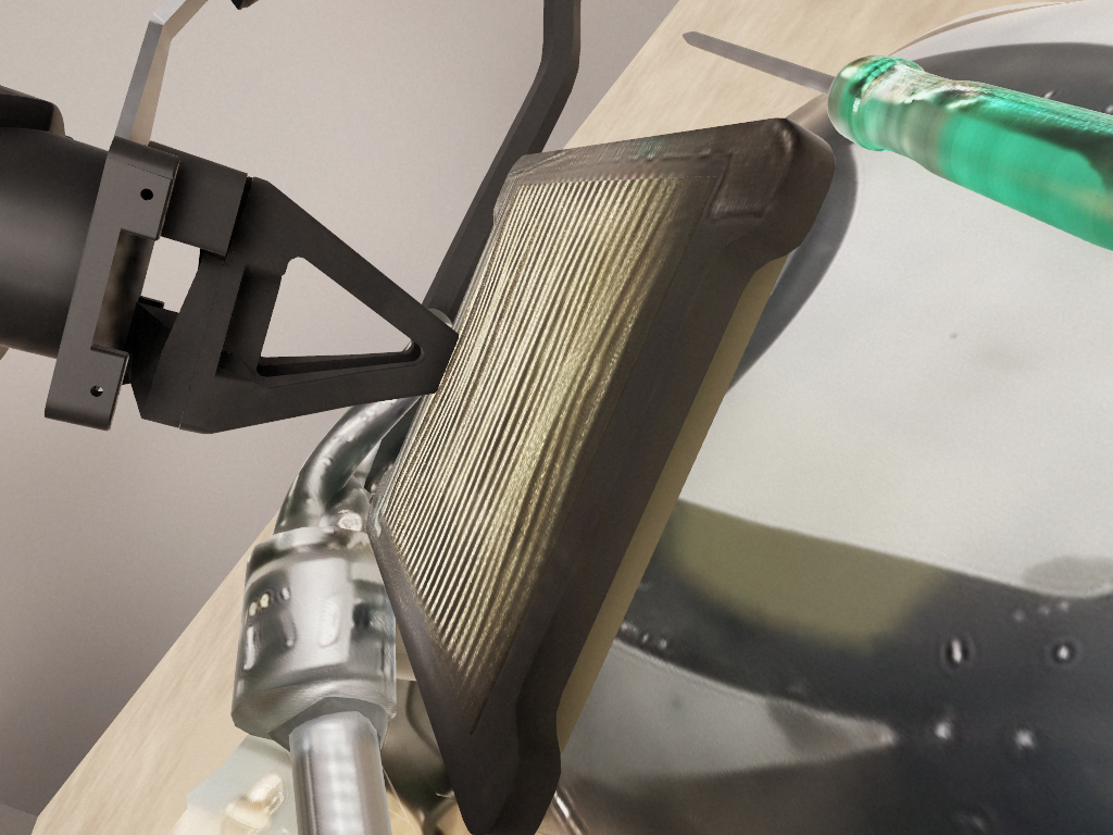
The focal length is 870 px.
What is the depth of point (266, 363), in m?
0.265
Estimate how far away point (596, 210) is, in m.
0.194
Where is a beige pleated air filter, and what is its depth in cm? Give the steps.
Position in the image: (499, 519)
Endpoints: (427, 713), (691, 130)
Size in pixels = sqrt((691 - 427)**2 + (713 - 130)**2) = 640 px
Physical size ~ 12.9 cm
Depth = focal length * physical size / size in pixels = 870 * 12.9 / 640 = 17.5 cm
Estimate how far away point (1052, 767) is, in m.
0.173
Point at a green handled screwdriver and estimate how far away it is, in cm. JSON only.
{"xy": [1008, 148], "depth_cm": 19.7}
